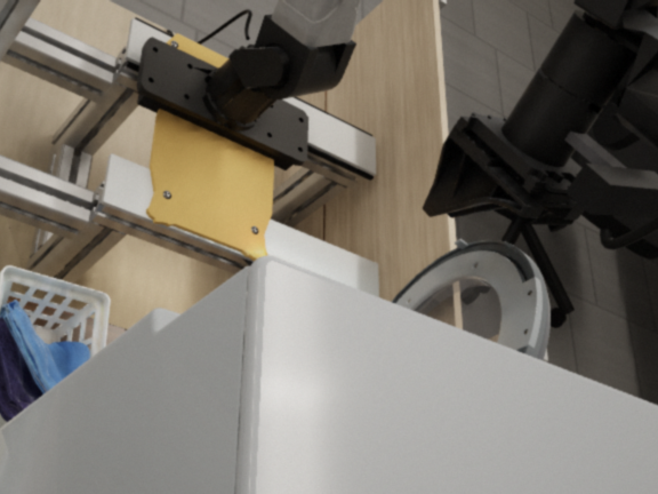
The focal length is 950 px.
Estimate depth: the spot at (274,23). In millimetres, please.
about 861 millimeters
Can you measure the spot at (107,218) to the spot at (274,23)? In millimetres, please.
about 240 millimeters
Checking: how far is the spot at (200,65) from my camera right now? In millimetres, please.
about 964 millimeters
